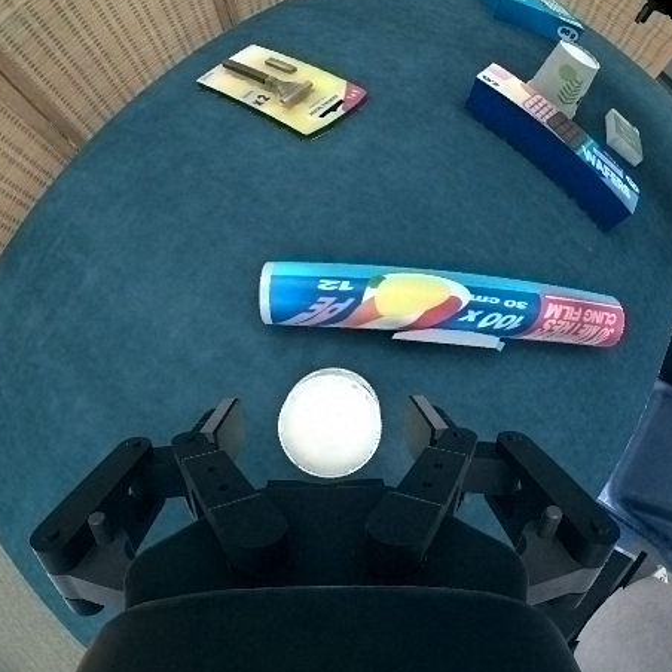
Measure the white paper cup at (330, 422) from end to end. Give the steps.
True size ≈ 5.2 cm
Opposite edges: (278, 422), (380, 422)
Size in pixels = 380 − 278 = 102 px
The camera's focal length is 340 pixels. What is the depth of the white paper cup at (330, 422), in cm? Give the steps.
Distance = focal length × true size / size in pixels = 340 × 5.2 / 102 = 17.3 cm
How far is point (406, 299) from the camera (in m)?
0.214
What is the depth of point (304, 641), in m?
0.020
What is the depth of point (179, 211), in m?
0.283
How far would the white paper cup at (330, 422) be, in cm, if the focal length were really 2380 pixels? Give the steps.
Distance = focal length × true size / size in pixels = 2380 × 5.2 / 102 = 121.3 cm
